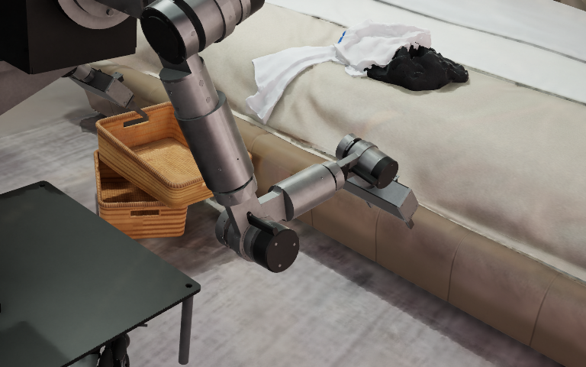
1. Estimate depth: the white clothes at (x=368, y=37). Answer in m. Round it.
Around 2.0 m.
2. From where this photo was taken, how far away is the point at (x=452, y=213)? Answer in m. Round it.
Around 1.8 m.
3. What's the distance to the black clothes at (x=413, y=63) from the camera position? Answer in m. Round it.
Around 2.0 m.
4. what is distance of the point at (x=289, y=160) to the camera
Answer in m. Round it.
Around 2.0 m.
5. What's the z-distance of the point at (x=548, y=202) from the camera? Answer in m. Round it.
Around 1.6 m.
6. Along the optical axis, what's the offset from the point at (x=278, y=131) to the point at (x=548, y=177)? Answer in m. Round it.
Around -0.4 m.
